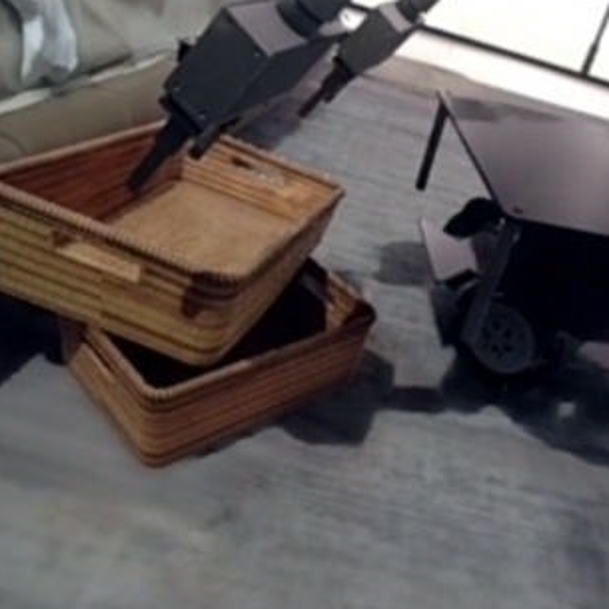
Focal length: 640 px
What is the distance between the camera and the brown woven basket @ (236, 232) in cm? Answer in JSON.
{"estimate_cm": 95.2}

The spot at pixel (212, 66) is it farther from camera than the spot at pixel (386, 76)? Answer in JSON.
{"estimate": false}

What's the camera's distance to the spot at pixel (408, 244) in cm? Answer in JSON.
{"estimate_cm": 132.1}

What distance is the spot at pixel (266, 172) from the camera at in cm? Answer in JSON.
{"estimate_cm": 148.5}

Could you check if the spot at pixel (58, 116) is closer to the camera than 200 centimetres? Answer in JSON.
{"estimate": true}

